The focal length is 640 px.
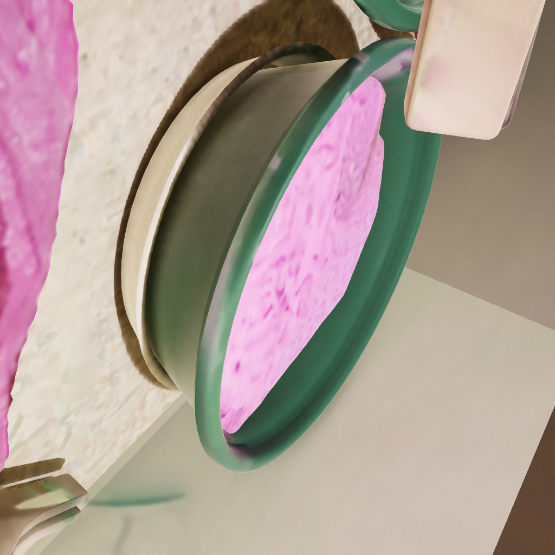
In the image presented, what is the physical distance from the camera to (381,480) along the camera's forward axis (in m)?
0.628

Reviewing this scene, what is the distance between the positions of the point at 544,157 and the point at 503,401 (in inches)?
21.50

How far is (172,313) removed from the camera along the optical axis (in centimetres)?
44.9

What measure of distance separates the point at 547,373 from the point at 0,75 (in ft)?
2.178

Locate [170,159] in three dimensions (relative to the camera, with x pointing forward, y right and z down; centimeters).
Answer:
(45.2, -7.5, -8.3)

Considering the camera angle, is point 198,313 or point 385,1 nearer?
point 385,1

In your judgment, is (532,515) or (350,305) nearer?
(532,515)

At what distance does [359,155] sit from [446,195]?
1.538 feet

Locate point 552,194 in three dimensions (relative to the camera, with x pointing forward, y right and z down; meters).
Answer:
(1.003, 0.429, -0.130)

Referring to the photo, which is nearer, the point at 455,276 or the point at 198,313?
the point at 198,313

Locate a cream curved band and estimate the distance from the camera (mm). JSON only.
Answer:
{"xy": [141, 212], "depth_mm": 464}

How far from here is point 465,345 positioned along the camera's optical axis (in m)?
0.762

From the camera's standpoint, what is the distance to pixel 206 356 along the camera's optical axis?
1.323ft

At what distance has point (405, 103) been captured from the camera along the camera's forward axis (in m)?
0.181

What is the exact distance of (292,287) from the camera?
54.6cm

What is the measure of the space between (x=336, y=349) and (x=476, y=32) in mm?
564

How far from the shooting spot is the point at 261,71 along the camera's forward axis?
0.513 metres

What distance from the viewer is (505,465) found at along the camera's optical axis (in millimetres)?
644
